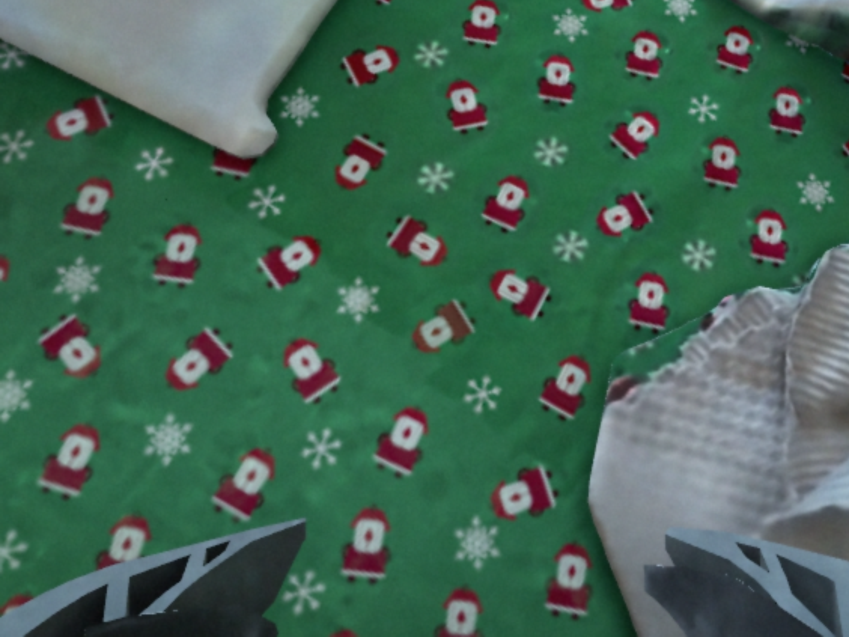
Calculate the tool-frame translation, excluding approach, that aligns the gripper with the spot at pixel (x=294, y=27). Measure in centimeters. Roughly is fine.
7 cm to the left, then 15 cm up
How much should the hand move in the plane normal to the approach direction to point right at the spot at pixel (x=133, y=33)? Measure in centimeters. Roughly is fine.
13 cm to the left, then 15 cm up
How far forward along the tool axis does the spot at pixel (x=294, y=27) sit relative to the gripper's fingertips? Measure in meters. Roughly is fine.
0.08 m
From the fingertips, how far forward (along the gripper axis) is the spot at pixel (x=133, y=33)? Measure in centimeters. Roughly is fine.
8 cm
